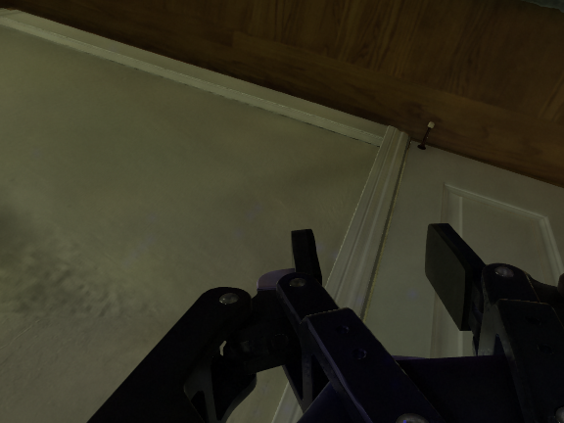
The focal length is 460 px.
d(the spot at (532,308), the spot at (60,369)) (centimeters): 56.4
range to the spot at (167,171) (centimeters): 92.9
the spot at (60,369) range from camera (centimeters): 53.8
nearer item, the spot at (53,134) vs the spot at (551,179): spot at (53,134)
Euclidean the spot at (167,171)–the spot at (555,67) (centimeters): 97.0
